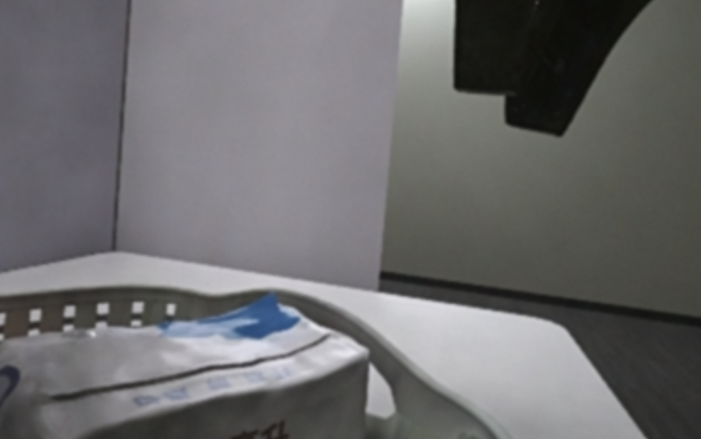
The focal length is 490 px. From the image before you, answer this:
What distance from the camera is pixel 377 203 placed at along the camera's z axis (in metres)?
0.626

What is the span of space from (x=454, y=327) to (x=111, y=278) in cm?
38.1

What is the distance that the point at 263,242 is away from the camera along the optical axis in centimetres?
65.1

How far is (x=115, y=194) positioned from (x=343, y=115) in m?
0.363

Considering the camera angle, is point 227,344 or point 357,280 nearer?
point 227,344

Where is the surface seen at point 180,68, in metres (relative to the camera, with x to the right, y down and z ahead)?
(-0.247, -0.217, 0.658)

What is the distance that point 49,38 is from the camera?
533 mm

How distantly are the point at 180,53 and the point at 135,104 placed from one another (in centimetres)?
10.3

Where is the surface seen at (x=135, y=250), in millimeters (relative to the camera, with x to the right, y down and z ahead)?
(-326, 46, 689)

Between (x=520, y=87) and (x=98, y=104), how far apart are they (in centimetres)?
63.4

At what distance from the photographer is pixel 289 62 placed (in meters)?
0.628

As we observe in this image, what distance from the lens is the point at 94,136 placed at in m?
0.629

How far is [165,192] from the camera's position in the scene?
0.674m

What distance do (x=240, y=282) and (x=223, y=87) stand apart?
0.269 meters

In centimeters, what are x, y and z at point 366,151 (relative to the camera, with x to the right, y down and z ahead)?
(1.3, -8.7, 62.3)

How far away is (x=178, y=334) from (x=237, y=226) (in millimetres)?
580

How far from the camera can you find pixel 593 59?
191 millimetres

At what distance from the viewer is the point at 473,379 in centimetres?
38.2

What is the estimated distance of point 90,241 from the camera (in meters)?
0.645
